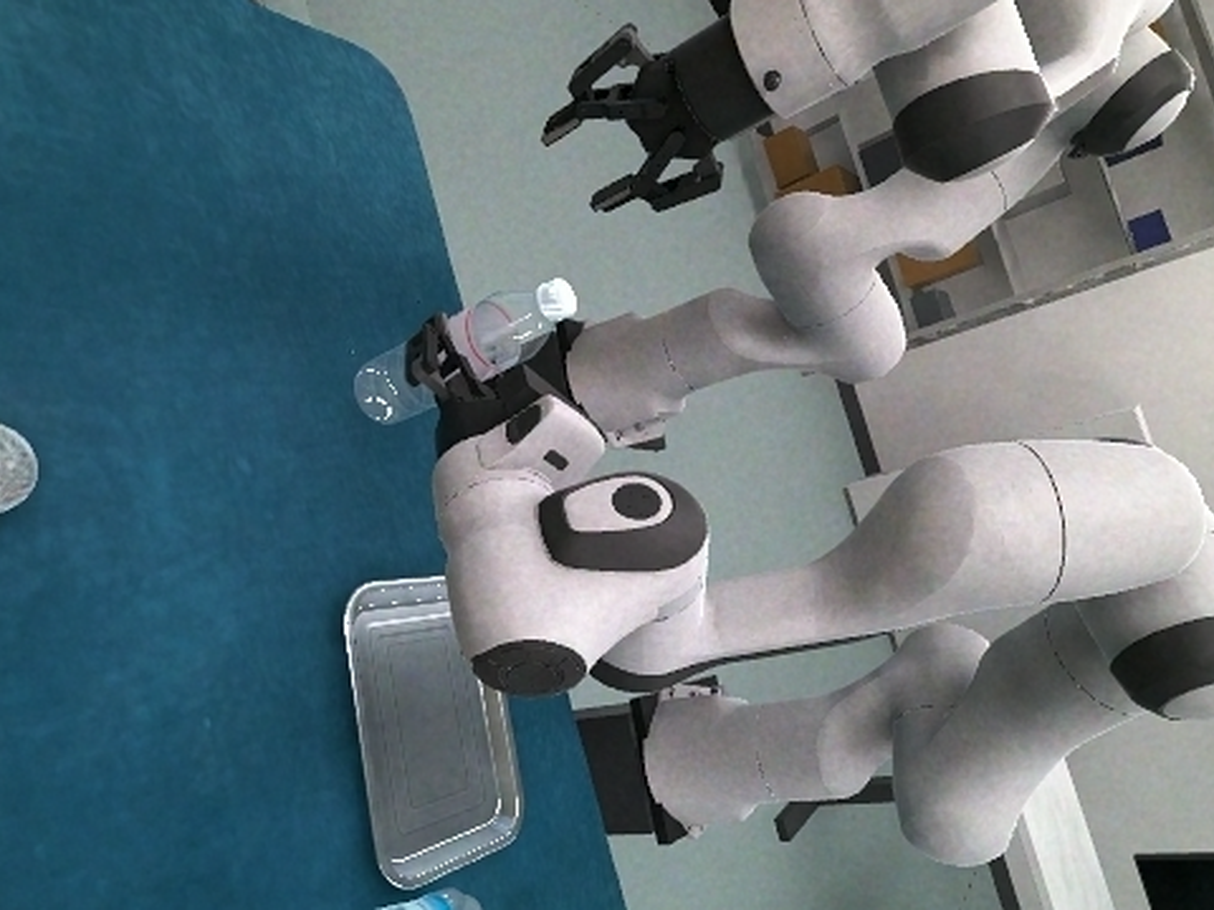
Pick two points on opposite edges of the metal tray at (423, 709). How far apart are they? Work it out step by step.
Physical size ≈ 25.8 cm
Edges: (414, 578), (455, 869)
Size in pixels = √((455 − 414)² + (869 − 578)²) = 294 px
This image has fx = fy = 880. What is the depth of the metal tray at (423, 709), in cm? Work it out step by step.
Distance from the camera = focal length × physical size ÷ size in pixels = 880 × 25.8 ÷ 294 = 77.2 cm
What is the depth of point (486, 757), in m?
0.866
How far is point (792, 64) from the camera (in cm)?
56.9
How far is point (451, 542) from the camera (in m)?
0.601
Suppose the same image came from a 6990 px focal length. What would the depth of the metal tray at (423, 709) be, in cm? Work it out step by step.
Distance from the camera = focal length × physical size ÷ size in pixels = 6990 × 25.8 ÷ 294 = 613.4 cm
